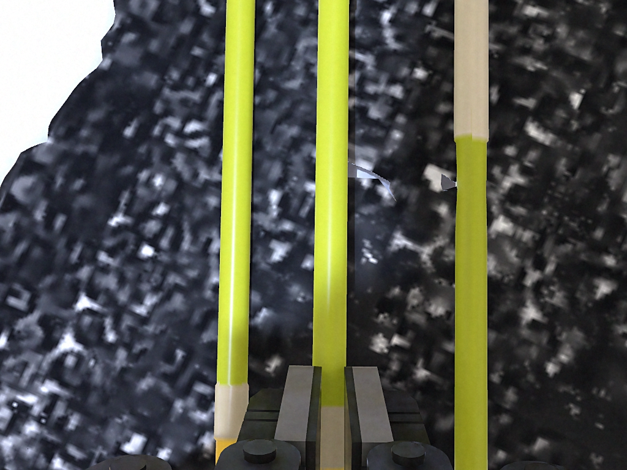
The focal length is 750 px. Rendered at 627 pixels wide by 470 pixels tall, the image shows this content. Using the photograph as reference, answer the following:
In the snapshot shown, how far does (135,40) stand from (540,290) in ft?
0.37

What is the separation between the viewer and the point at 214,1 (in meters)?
0.19

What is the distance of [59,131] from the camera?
0.18 m

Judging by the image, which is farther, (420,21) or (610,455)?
(420,21)

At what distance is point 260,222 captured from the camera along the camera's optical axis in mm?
177

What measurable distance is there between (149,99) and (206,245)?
0.129 feet

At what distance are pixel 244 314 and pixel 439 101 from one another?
0.07 meters

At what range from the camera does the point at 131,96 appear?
0.606 ft

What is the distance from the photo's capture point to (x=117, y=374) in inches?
6.97

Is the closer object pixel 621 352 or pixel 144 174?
pixel 621 352

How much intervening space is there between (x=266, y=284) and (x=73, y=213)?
51 mm

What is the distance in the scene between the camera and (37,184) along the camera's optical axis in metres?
0.18

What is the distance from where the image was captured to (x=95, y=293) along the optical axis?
0.18m

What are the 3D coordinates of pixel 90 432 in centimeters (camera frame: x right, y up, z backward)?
(-5.2, -4.6, -17.6)

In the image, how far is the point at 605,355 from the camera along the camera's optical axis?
0.16 m

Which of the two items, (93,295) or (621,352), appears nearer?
(621,352)

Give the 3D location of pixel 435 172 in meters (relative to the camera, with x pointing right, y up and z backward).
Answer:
(0.028, 0.014, -0.171)
